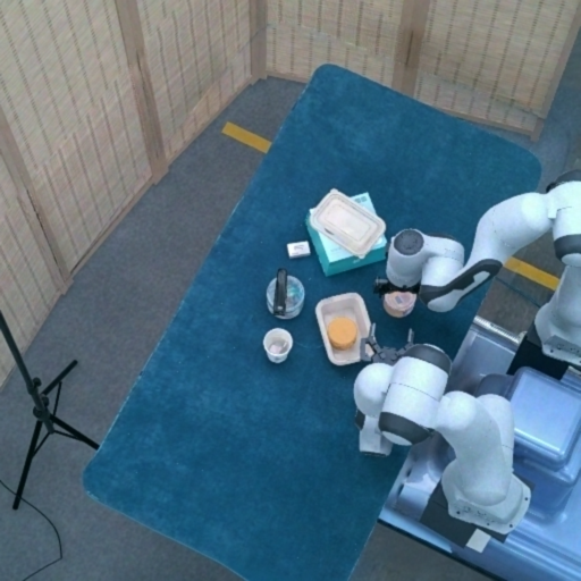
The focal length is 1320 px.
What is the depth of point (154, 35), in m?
3.764
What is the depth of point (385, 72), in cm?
437.3
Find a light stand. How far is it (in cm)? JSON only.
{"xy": [45, 419], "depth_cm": 375.9}
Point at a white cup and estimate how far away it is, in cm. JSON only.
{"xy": [275, 338], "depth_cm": 342.4}
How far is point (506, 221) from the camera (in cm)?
287.7
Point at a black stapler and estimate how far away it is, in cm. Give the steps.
Location: (279, 296)
Edges: (278, 315), (283, 267)
Apparent span = √((283 − 278)² + (315 − 267)²) = 48 px
True span ≈ 12.3 cm
Distance from the camera = focal length × true span ÷ apparent span = 1320 × 12.3 ÷ 48 = 338.3 cm
